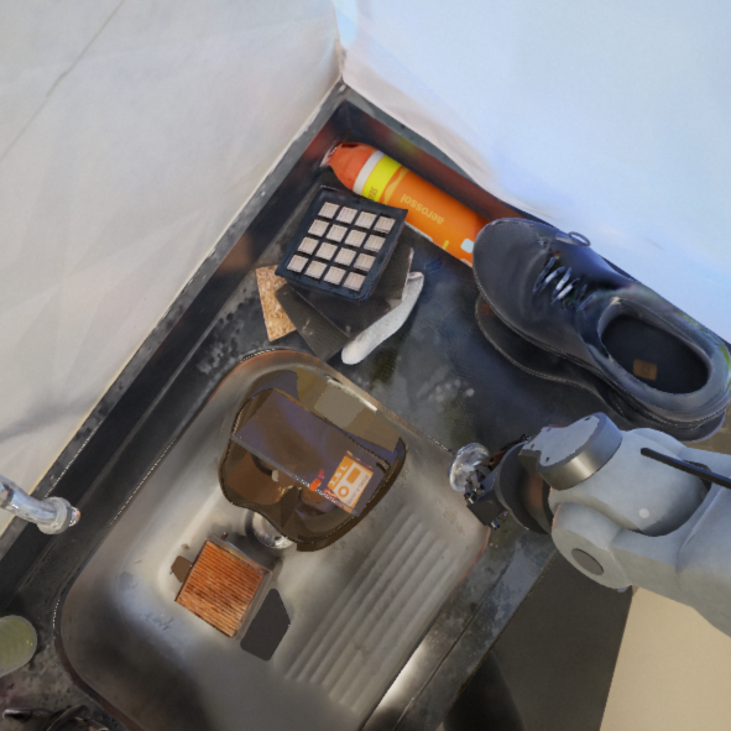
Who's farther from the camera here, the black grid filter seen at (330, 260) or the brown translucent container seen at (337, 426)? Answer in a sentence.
The more distant is the brown translucent container.
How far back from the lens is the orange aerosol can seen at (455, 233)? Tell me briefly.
Maybe 78.9 cm.
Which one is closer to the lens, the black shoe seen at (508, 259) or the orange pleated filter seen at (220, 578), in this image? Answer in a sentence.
Pretty sure it's the black shoe.
